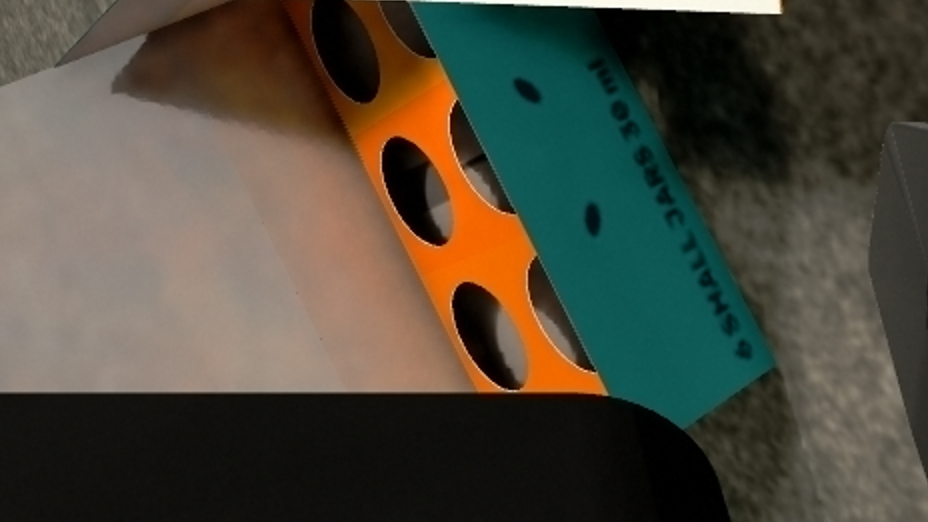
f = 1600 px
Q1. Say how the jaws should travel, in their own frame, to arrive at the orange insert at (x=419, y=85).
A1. 0.006 metres right; 0.156 metres down; 0.379 metres forward

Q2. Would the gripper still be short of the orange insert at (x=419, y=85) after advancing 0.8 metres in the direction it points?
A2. no

